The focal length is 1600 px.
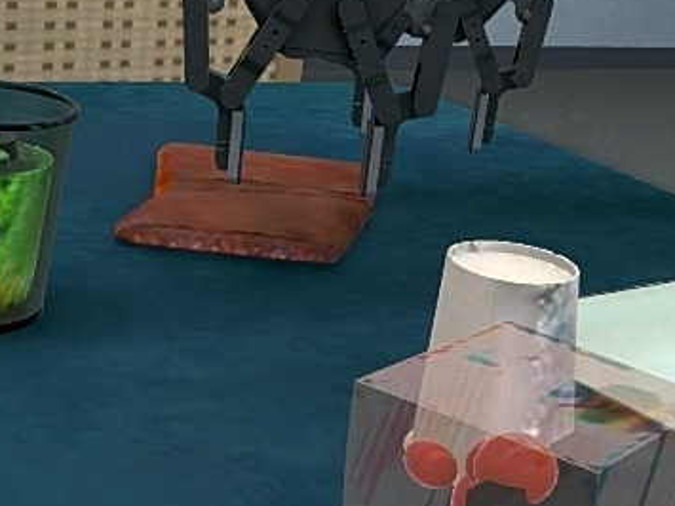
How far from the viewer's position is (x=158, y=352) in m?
0.734

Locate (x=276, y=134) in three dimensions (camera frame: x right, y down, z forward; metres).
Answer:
(-0.044, -0.086, 1.164)

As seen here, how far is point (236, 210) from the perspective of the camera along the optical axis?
916mm

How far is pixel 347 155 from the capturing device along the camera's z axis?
1130mm

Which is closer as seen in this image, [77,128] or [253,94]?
[77,128]

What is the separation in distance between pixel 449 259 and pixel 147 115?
0.579 meters

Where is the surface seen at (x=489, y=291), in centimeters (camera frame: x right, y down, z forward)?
(5.9, 1.5, 61.5)

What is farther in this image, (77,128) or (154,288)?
(77,128)

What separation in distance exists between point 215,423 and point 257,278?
0.630 feet

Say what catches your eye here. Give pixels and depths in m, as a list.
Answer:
- translucent box (468, 467): 0.455 m
- reddish-brown pouch (234, 215): 0.906 m

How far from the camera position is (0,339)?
0.728 m

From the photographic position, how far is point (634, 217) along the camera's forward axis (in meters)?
1.061

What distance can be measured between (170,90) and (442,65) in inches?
19.55

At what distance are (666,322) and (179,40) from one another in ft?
2.776

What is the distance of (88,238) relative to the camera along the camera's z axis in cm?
88.1

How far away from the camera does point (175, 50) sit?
5.193ft

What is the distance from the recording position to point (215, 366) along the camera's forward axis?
2.384ft

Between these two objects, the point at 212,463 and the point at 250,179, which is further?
the point at 250,179
